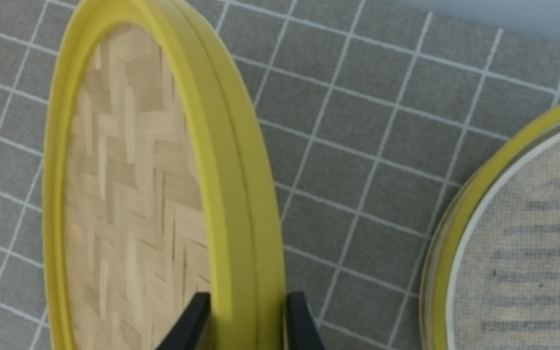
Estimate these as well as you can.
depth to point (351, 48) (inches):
14.1
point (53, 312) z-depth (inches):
13.2
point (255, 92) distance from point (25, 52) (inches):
7.8
